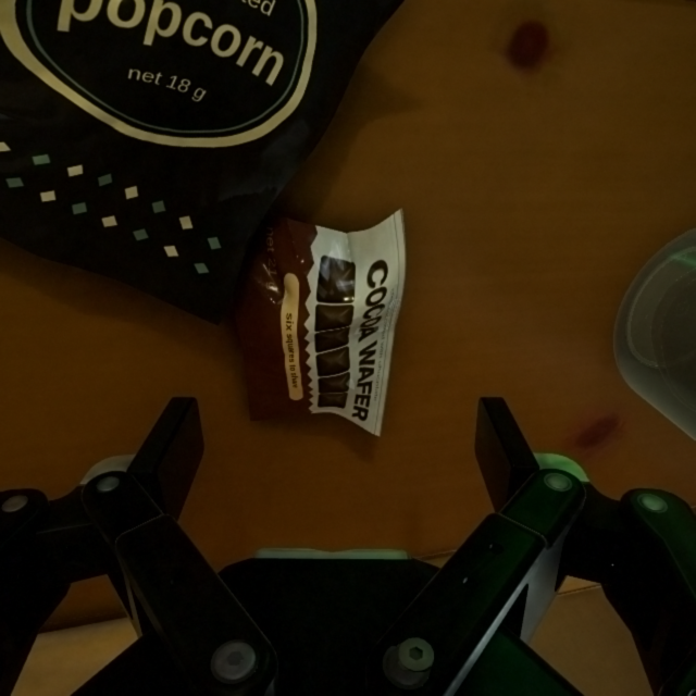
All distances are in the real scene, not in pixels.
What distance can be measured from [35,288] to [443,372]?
0.634 ft

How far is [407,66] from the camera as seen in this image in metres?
0.212

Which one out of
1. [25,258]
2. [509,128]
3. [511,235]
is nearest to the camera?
[25,258]

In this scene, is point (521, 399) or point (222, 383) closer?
point (222, 383)

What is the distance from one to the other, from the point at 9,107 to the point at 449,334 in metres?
0.203

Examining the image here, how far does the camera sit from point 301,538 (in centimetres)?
30.1

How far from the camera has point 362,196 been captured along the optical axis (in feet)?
0.751

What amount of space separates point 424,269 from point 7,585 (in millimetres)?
198

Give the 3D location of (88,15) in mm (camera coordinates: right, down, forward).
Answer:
(-73, -94, 147)

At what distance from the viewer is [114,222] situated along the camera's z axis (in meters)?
0.181

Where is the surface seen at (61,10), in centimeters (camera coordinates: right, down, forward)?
(-8.0, -9.5, 14.6)

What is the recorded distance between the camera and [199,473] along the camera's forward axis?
26.5 cm

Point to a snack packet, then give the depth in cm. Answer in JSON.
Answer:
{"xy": [334, 350], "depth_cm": 21.4}

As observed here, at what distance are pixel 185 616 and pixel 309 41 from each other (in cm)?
16.2

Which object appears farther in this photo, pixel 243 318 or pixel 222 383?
pixel 222 383

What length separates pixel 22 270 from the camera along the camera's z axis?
20.6 cm

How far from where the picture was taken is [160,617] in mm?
82

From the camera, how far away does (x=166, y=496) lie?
131 millimetres
